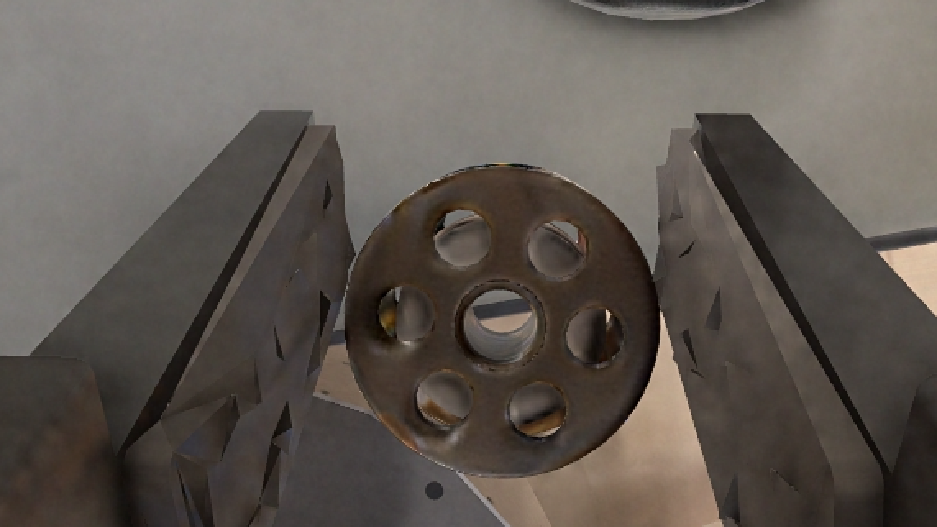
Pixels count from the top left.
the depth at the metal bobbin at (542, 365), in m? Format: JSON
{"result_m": 0.071}
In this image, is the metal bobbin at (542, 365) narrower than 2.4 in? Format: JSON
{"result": true}
